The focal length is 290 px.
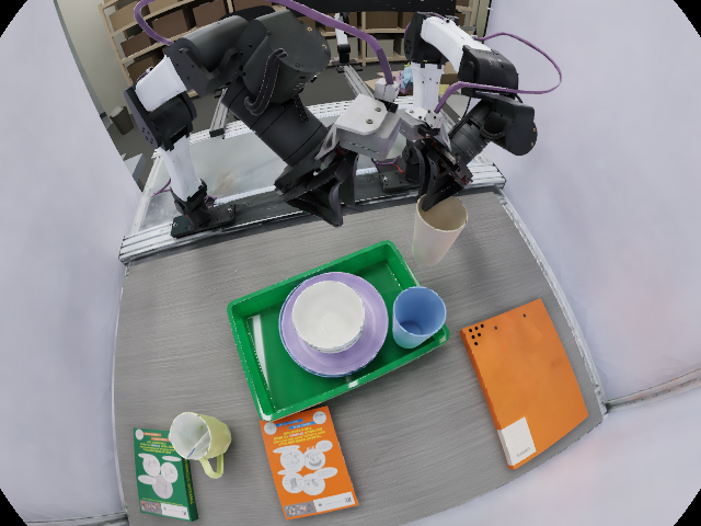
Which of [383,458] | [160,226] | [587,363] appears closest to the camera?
[383,458]

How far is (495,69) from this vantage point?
0.989 ft

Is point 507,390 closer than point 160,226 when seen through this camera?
Yes

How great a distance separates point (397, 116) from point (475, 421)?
0.531 metres

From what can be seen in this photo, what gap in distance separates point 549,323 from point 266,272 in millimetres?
671

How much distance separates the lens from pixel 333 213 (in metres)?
0.340

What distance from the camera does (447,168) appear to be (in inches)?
15.21

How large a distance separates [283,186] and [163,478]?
0.593 m

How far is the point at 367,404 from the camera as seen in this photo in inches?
19.30

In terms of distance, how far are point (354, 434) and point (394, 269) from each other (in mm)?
350

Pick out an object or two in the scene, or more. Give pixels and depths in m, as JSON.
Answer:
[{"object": "light green mug", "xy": [192, 427], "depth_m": 0.413}, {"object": "large orange flat box", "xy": [520, 406], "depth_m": 0.447}, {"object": "blue cup", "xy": [423, 317], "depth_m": 0.527}, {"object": "beige cup", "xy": [447, 212], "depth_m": 0.487}, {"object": "green book", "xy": [158, 484], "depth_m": 0.358}, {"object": "small orange book", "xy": [296, 444], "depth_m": 0.429}]

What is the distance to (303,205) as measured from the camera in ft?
1.097

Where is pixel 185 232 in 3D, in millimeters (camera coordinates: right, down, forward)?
(-454, -83, 700)

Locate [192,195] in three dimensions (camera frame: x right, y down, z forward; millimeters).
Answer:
(-370, -157, 589)

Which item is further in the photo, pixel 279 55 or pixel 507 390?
pixel 507 390

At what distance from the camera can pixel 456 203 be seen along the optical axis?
1.513 ft

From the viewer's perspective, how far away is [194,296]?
2.021 ft

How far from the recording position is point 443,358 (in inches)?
20.90
